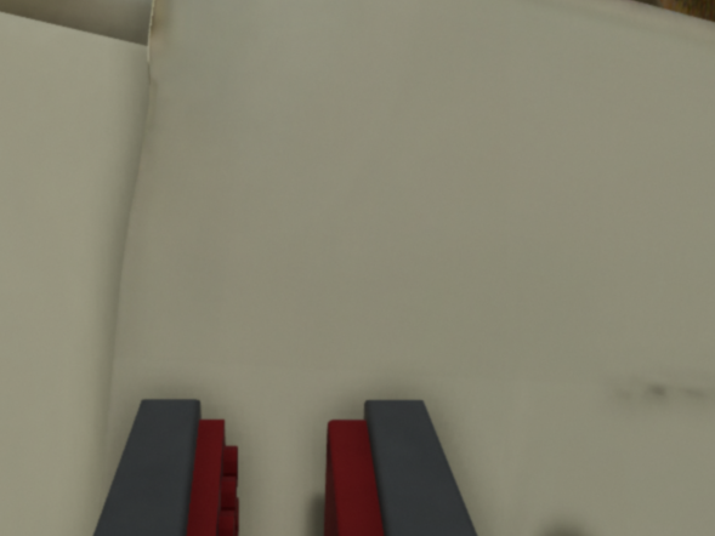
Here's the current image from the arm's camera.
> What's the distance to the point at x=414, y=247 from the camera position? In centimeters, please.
9.4 centimeters
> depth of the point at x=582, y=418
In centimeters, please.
9.2 centimeters
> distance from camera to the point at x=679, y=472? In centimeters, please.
9.2 centimeters
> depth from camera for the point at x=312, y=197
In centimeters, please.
9.4 centimeters
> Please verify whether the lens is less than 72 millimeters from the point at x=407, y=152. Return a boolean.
false
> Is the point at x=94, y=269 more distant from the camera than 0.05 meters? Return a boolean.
true
